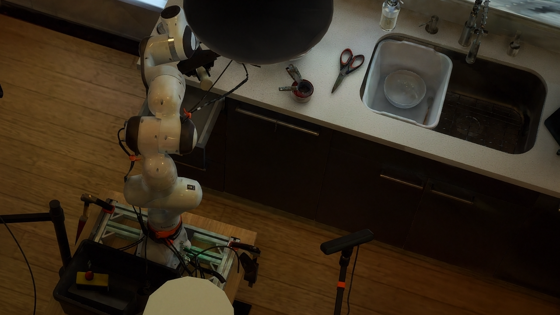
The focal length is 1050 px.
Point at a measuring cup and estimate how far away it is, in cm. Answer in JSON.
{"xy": [303, 85], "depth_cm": 392.4}
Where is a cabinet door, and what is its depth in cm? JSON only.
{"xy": [343, 201], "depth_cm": 438.5}
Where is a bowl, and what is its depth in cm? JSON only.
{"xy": [406, 94], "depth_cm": 424.2}
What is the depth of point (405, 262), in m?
4.636
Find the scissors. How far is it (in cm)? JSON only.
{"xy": [338, 80], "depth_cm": 398.4}
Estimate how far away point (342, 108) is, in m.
3.931
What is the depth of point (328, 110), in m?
3.922
